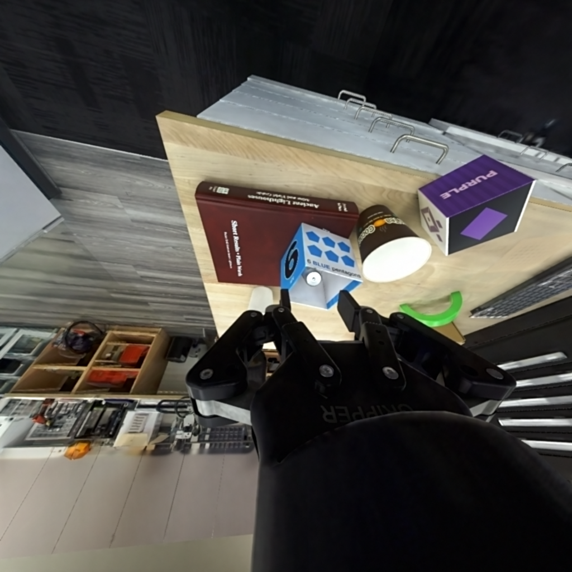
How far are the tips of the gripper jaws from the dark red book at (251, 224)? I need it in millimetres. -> 175 mm
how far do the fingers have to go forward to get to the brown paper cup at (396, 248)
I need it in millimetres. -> 145 mm
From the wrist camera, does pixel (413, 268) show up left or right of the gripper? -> right
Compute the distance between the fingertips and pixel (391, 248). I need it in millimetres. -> 224 mm
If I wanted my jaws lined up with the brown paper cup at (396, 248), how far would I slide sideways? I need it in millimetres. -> right: 166 mm
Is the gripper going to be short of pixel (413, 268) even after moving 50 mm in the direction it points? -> yes
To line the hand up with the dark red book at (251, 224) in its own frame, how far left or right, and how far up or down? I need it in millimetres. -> left: 76 mm, then up: 56 mm
